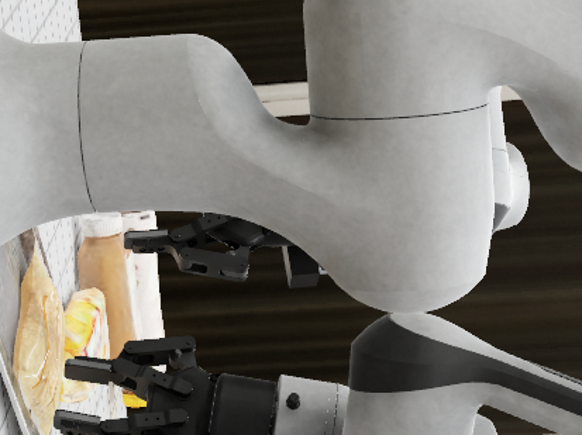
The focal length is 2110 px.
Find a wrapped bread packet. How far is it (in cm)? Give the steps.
Position in the image: (30, 349)
Opposite edges: (33, 423), (45, 266)
Span in the image = sqrt((45 - 33)^2 + (423 - 266)^2) = 157 px
Physical span ≈ 13.8 cm
Depth = focal length * physical span / span in the image = 2110 * 13.8 / 157 = 185.5 cm
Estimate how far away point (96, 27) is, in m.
2.793
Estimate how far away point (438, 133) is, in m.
1.259
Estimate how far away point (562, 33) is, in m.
1.269
